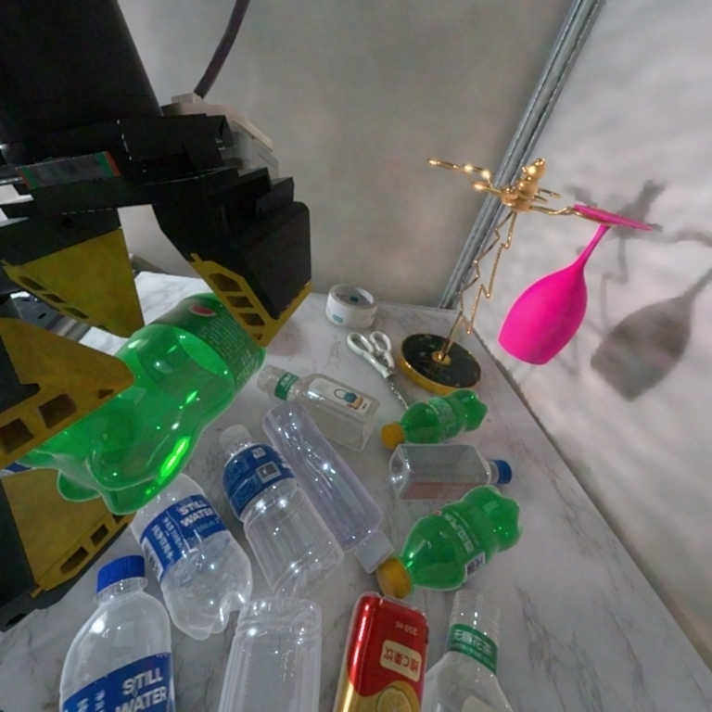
the clear plastic bottle located at (320, 391) distance from pixel (328, 654) (inches): 9.5
camera-to-pink wine glass located at (526, 338) distance (inches): 14.7
the clear plastic bottle located at (320, 391) depth from viewpoint (inches): 15.4
farther one between pixel (649, 641) and pixel (244, 374): pixel (649, 641)
